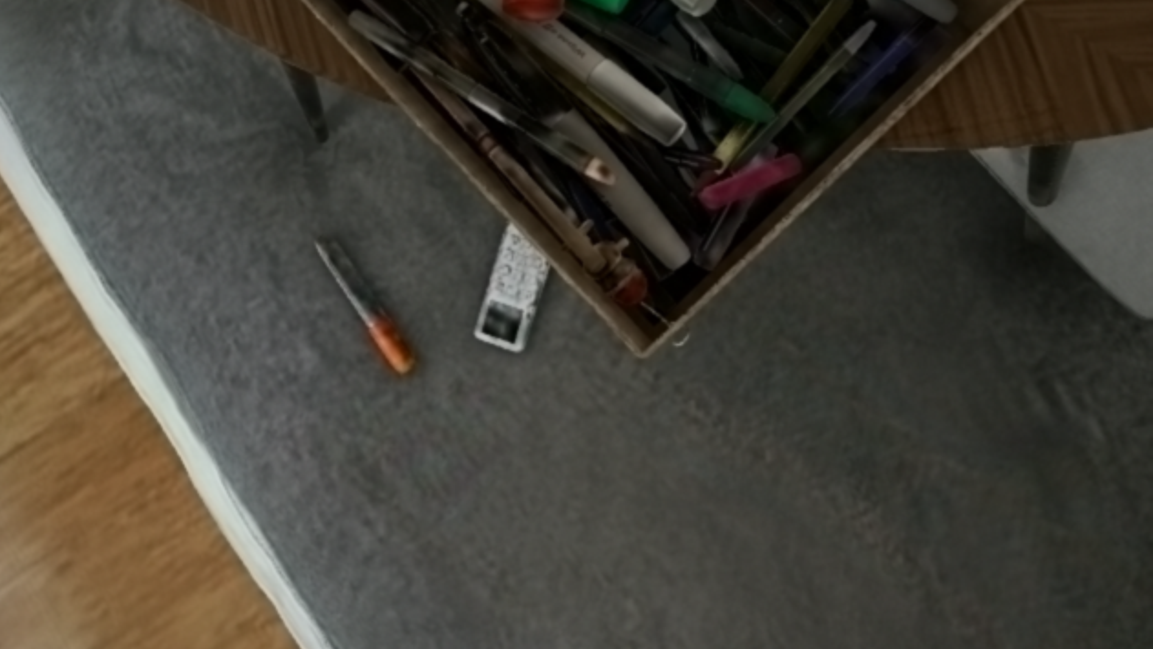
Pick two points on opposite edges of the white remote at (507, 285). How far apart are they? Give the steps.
Physical size ≈ 4.6 cm
Endpoints: (490, 280), (540, 295)
Size in pixels = √((540 − 490)² + (295 − 280)²) = 52 px
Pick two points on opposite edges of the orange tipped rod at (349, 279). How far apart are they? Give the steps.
Physical size ≈ 9.2 cm
Endpoints: (320, 236), (378, 322)
Size in pixels = √((378 − 320)² + (322 − 236)²) = 104 px
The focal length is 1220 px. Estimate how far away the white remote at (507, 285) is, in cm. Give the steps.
Distance = focal length × physical size / size in pixels = 1220 × 4.6 / 52 = 107.9 cm
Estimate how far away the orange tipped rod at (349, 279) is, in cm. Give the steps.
Distance = focal length × physical size / size in pixels = 1220 × 9.2 / 104 = 107.9 cm
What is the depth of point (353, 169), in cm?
109.9
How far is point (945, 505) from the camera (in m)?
0.96
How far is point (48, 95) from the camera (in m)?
1.17
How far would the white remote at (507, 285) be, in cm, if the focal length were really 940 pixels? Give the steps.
Distance = focal length × physical size / size in pixels = 940 × 4.6 / 52 = 83.2 cm
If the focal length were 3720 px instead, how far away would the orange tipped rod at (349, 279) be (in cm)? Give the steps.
Distance = focal length × physical size / size in pixels = 3720 × 9.2 / 104 = 329.1 cm
